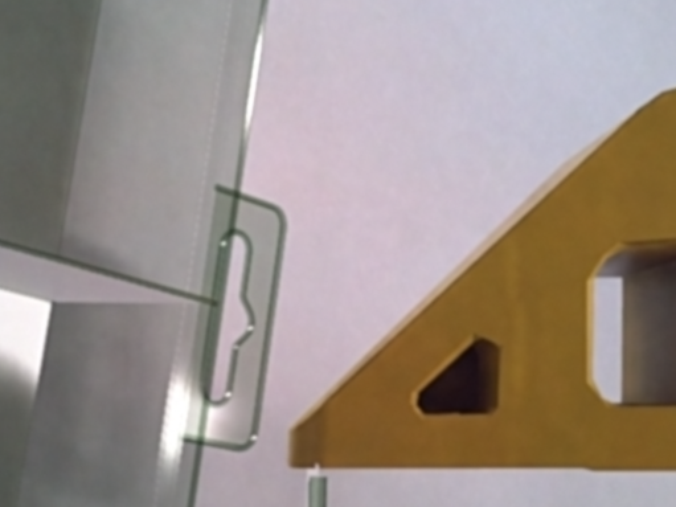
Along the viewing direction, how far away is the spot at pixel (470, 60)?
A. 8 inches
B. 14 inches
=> B.
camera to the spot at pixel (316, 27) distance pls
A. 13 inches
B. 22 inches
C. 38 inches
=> A.
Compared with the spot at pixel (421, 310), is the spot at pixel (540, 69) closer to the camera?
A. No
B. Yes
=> A.
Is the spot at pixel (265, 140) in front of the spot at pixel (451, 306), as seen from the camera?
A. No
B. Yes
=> A.
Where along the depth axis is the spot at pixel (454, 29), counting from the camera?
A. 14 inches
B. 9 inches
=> A.
